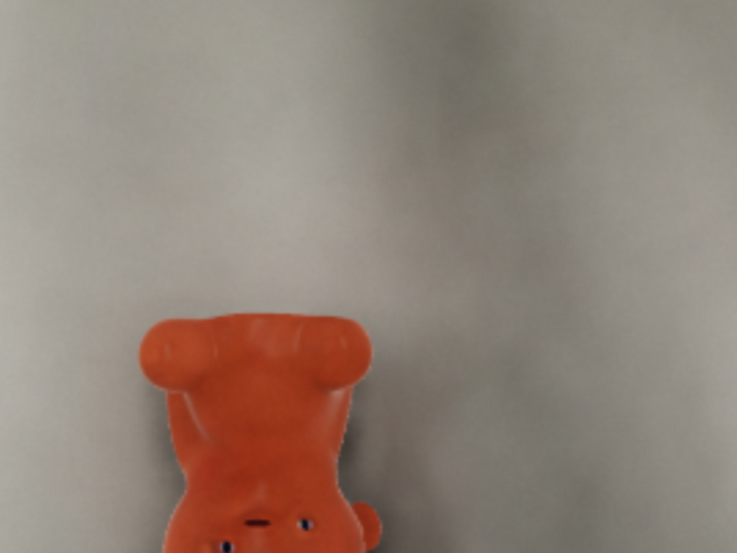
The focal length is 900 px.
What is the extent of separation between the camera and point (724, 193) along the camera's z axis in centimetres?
29.5

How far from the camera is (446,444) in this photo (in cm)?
26.4

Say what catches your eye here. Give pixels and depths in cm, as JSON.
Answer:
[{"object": "red toy", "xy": [298, 535], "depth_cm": 21.9}]

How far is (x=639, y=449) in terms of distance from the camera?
27.2 cm

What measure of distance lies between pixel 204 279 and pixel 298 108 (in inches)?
2.47

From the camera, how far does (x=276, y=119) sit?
282 mm

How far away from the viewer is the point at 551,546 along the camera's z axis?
0.262 meters

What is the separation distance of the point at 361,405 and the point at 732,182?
0.137 meters

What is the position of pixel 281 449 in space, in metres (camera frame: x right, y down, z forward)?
(-0.022, 0.043, 0.224)

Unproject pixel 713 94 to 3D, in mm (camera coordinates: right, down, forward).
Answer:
(109, -59, 303)

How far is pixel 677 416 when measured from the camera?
276 mm

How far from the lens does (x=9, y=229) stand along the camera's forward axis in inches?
10.30

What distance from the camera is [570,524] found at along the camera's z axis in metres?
0.264
